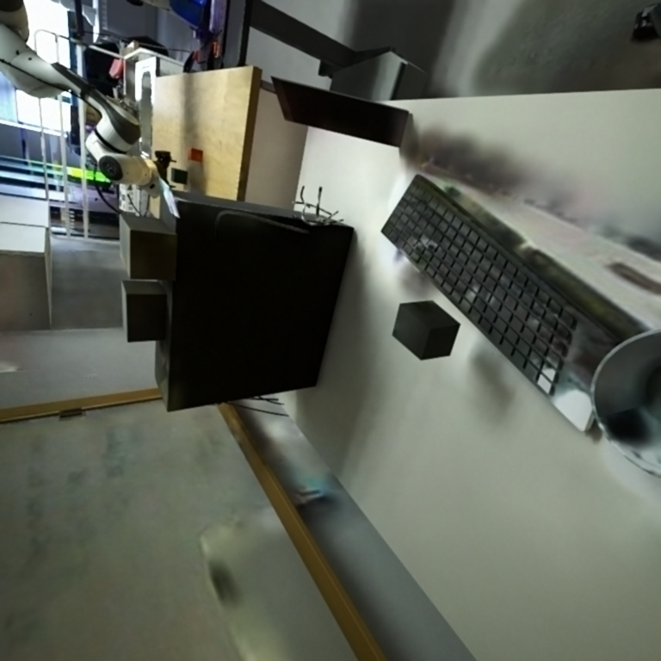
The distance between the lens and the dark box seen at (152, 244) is 24.0 inches.
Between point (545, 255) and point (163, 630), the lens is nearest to point (545, 255).
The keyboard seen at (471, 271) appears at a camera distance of 22.9 inches.
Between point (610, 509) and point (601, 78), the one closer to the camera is point (610, 509).
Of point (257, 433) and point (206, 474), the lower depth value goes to point (206, 474).
